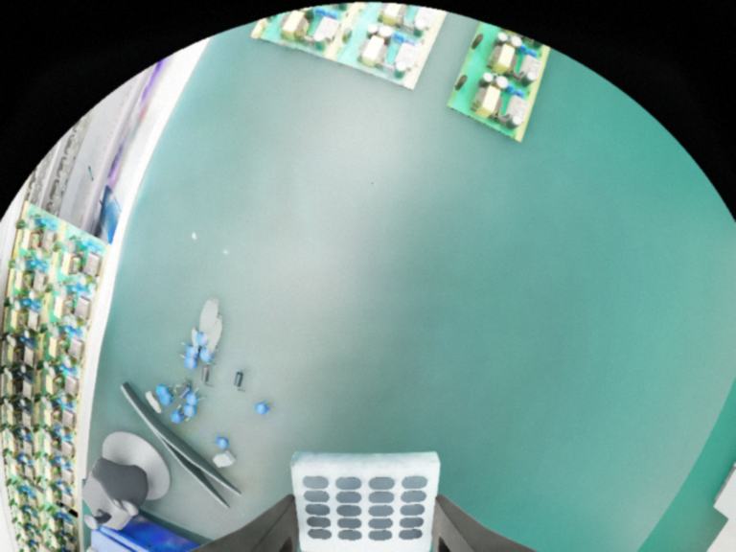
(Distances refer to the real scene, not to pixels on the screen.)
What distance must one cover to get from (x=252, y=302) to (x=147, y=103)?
23.7 centimetres

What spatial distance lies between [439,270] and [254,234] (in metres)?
0.099

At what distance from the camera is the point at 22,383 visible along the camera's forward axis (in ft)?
0.671

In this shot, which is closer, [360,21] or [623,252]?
[360,21]

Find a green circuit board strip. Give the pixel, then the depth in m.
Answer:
(501, 88), 0.177 m

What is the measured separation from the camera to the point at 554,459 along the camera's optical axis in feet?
0.699

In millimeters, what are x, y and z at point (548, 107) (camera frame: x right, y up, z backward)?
(107, 99, -192)

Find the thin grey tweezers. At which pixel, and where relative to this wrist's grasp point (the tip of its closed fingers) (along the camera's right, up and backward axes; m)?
(180, 448), offset (-0.111, -0.027, -0.084)

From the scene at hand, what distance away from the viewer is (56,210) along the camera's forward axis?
0.231m

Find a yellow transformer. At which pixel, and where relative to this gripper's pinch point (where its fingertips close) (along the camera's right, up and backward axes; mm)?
(296, 31), offset (-37, 206, -63)

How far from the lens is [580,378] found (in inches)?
8.20

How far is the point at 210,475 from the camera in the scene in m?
0.204

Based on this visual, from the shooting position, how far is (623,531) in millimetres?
226

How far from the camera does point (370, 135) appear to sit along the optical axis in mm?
190

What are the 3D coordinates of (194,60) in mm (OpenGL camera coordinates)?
(-106, 132, -190)

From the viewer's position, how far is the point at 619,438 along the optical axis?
215 mm

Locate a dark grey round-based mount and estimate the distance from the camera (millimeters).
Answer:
(126, 468), 181 millimeters

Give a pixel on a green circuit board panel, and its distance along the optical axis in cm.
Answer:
[47,402], 19.6 cm

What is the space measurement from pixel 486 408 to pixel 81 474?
1.003 ft

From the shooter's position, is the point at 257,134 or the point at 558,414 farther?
the point at 558,414

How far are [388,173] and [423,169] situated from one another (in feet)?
0.061
